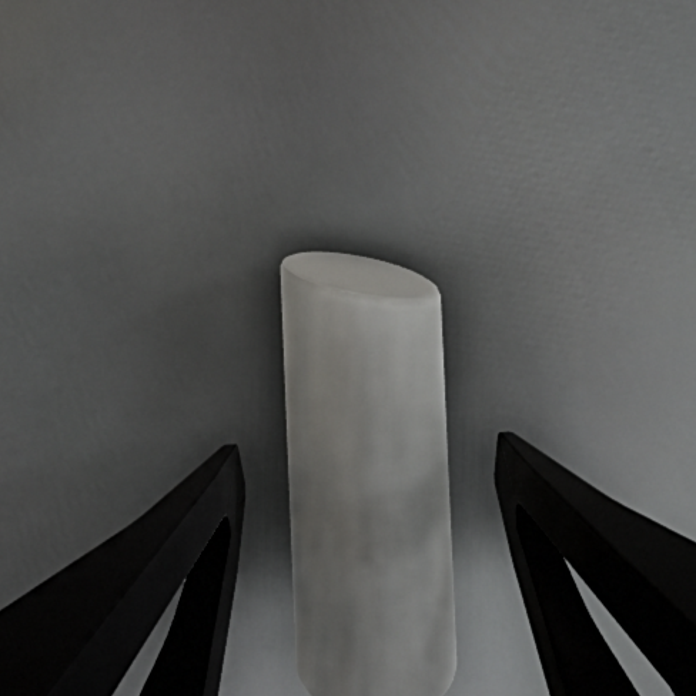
In this image, which is closer: the spot at pixel (344, 432) or the spot at pixel (91, 682)? the spot at pixel (91, 682)
Can you measure the small white cylinder seen at (345, 658) to the spot at pixel (576, 559) in m? A rough figure will do. approx. 0.05 m
I'd like to know the distance between the spot at pixel (211, 458) and the spot at pixel (91, 682). Measure in m. A rough figure will do. approx. 0.05 m
